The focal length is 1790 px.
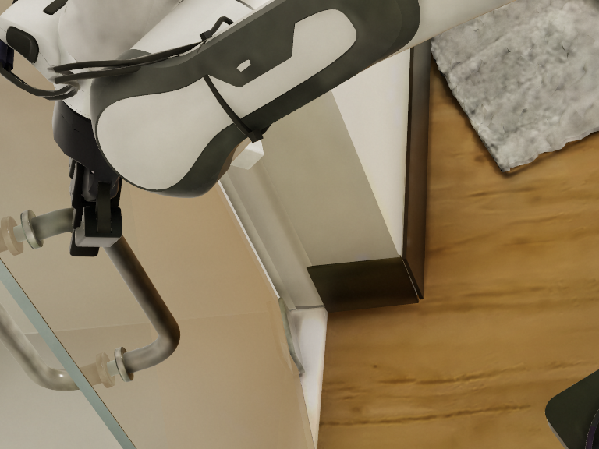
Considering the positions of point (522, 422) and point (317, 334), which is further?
point (317, 334)

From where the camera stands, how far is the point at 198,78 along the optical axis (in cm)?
105.2

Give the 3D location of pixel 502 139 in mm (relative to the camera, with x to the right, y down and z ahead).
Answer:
(313, -132, 2767)

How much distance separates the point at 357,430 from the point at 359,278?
22.3 cm

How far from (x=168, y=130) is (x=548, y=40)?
6.081 feet

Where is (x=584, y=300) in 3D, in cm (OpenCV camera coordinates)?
(40.8, 10.9, 256.9)

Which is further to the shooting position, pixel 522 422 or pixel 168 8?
pixel 522 422

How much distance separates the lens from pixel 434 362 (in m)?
2.578

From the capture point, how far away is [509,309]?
8.514 feet

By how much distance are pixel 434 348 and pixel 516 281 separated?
158 mm

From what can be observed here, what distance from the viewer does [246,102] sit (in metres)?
1.046

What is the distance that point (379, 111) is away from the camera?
8.318 feet

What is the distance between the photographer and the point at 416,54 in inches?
110.52

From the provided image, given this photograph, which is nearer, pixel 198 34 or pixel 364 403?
pixel 198 34

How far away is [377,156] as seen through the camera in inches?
98.10

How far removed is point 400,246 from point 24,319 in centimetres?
61.6

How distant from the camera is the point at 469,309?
261.5cm
